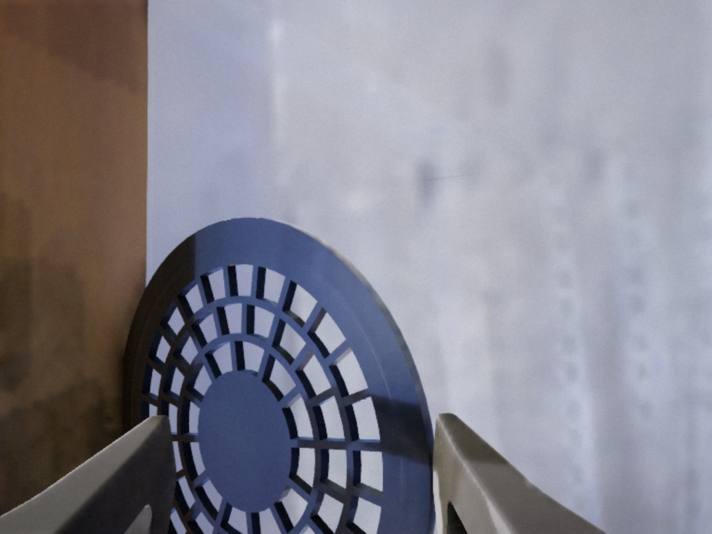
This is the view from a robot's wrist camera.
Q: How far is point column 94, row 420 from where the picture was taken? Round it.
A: about 7 inches
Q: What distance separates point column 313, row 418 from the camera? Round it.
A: about 5 inches
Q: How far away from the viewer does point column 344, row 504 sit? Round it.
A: about 5 inches
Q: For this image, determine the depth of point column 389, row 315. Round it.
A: about 5 inches
